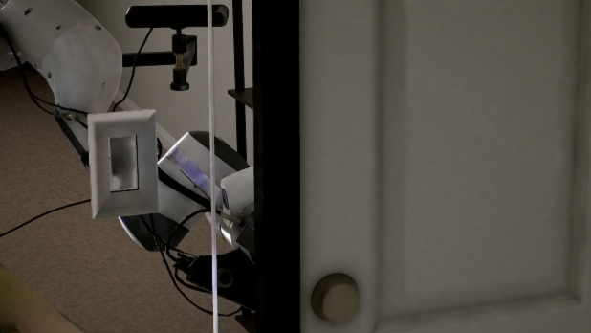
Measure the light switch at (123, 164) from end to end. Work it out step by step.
True size ≈ 12.4 cm
Endpoints: (121, 111), (126, 216)
Size in the image = √((126 − 121)² + (216 − 111)²) = 105 px
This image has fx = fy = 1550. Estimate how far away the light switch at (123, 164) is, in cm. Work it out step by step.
Depth = focal length × true size / size in the image = 1550 × 12.4 / 105 = 183.0 cm
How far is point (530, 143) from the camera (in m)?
1.925
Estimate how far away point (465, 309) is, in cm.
196.7
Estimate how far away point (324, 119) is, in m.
1.811
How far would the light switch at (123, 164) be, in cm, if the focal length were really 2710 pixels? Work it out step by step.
Depth = focal length × true size / size in the image = 2710 × 12.4 / 105 = 320.0 cm
